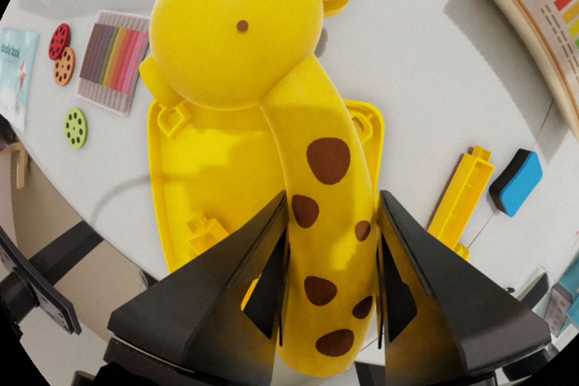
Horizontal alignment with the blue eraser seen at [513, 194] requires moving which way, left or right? right
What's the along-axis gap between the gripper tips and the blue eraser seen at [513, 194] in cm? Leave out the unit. 3.5
